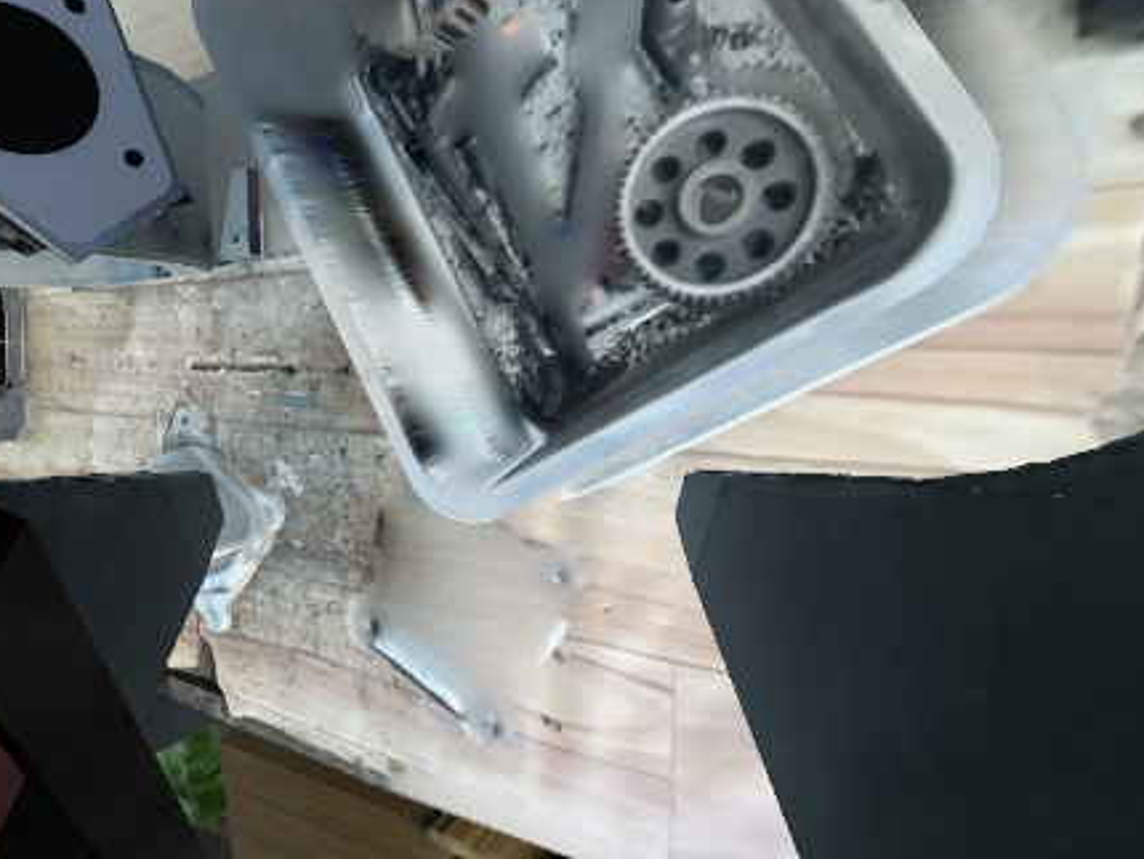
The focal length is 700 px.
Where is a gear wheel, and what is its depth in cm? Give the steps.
Position in the image: (650, 214)
Opposite edges: (614, 199), (837, 199)
Apparent span = 837 - 614 = 223 px
Real span ~ 7.1 cm
Distance from the camera = focal length * real span / apparent span = 700 * 7.1 / 223 = 22.3 cm
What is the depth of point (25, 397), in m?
0.497
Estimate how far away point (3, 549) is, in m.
0.015
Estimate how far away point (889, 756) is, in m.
0.066
